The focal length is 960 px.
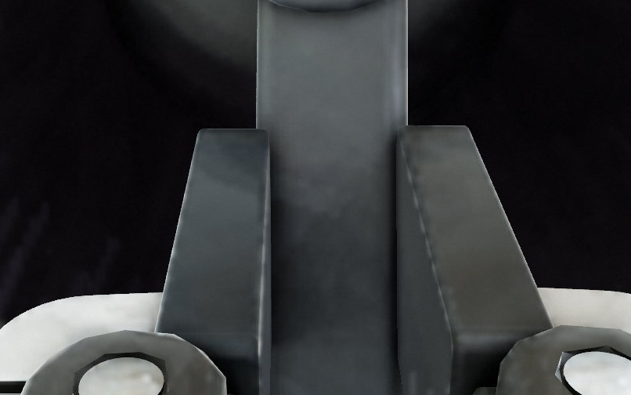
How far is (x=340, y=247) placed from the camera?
0.097m

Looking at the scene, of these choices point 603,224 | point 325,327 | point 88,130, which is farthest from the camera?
point 88,130

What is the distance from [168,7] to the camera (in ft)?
0.801

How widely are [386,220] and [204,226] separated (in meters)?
0.026

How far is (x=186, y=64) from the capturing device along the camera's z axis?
25.2 cm

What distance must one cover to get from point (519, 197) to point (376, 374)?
0.126 m

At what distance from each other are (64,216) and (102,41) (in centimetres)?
5.8

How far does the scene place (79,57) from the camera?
22.3cm

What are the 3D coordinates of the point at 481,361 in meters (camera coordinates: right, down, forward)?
(0.011, 0.011, 0.063)

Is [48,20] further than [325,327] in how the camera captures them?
Yes

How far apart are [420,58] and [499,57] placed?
21 millimetres

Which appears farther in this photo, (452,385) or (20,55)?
(20,55)

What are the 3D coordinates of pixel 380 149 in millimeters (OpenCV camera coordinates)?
(6, -5, 97)

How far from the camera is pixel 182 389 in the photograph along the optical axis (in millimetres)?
53

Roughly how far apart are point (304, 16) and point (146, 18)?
6.10 inches

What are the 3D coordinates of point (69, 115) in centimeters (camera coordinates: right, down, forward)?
(-5.5, -1.8, 21.2)

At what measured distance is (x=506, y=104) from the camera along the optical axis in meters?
0.234

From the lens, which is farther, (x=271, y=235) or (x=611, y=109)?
(x=611, y=109)

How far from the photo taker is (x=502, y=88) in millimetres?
238

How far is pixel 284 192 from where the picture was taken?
98 mm

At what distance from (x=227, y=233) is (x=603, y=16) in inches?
5.80

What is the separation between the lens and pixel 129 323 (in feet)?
0.223

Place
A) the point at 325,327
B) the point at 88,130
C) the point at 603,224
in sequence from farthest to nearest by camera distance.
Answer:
the point at 88,130 → the point at 603,224 → the point at 325,327
